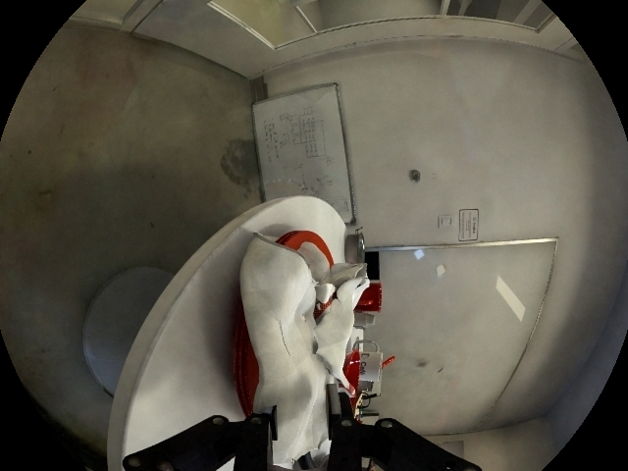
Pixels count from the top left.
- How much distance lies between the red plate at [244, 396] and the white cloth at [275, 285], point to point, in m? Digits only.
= 0.097
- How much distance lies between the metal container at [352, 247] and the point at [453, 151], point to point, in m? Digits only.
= 1.018
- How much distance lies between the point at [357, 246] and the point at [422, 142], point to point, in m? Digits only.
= 0.955
